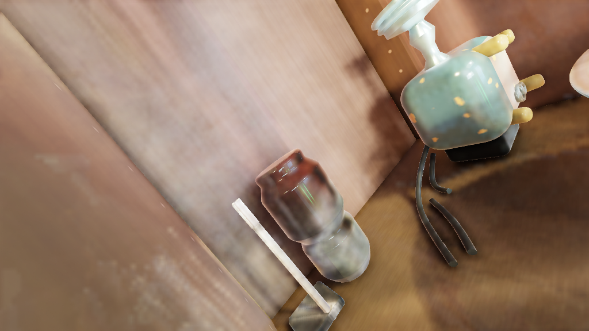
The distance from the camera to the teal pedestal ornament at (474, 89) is fifteen centimetres.
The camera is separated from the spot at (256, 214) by nineteen centimetres.
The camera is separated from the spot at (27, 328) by two centimetres.
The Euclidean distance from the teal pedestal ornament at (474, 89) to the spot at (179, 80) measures twenty-five centimetres.
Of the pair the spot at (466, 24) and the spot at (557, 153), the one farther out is the spot at (466, 24).
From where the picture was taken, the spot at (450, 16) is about twenty-one centimetres away.
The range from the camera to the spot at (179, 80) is eighteen centimetres.
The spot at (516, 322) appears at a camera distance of nine centimetres.
